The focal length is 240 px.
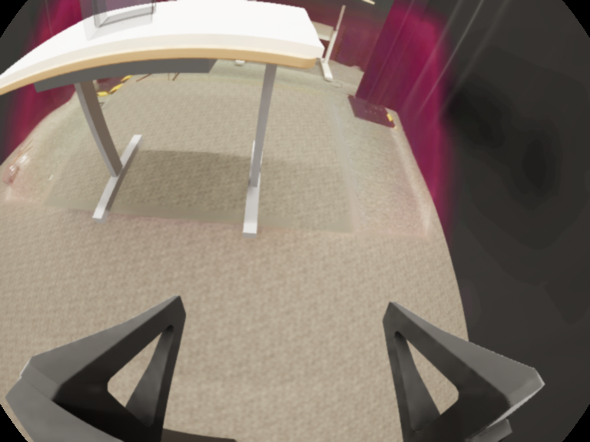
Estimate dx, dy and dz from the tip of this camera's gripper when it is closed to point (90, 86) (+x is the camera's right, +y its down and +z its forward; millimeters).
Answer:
(-708, -512, 414)

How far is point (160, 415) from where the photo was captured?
0.216 feet

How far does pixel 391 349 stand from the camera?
0.307ft

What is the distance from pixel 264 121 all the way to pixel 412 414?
2.525ft

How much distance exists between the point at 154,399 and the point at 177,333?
0.034m

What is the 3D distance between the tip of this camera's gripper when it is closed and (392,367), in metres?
0.058

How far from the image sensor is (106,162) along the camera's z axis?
777 mm

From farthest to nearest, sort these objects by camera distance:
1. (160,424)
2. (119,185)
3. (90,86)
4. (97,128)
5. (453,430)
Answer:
1. (119,185)
2. (97,128)
3. (90,86)
4. (160,424)
5. (453,430)

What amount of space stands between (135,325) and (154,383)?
3.2 centimetres

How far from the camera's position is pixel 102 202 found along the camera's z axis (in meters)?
0.784

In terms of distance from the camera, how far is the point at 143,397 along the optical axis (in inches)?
2.60

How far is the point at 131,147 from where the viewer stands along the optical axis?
966 millimetres

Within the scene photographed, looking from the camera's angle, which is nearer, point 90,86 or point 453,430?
point 453,430

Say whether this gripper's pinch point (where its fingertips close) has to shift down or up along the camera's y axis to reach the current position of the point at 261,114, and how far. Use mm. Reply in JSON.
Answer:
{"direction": "up", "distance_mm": 373}

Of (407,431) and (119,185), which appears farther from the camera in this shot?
(119,185)

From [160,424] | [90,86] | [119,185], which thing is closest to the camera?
[160,424]

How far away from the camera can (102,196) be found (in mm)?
798

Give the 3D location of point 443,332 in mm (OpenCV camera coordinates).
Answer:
(53, 40, 68)

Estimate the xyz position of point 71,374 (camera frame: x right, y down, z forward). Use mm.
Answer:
(-56, 38, 31)

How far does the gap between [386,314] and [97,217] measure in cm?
107.1

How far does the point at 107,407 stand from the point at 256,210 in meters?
0.900

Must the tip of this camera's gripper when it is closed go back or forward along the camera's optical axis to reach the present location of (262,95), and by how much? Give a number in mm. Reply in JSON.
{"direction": "forward", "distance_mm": 524}

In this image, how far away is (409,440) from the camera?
0.061 meters

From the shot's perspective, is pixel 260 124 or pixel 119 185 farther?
pixel 119 185

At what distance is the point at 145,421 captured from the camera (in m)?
0.058

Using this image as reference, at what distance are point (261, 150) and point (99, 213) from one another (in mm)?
726

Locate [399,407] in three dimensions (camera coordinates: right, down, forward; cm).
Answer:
(4.6, 8.2, 7.5)
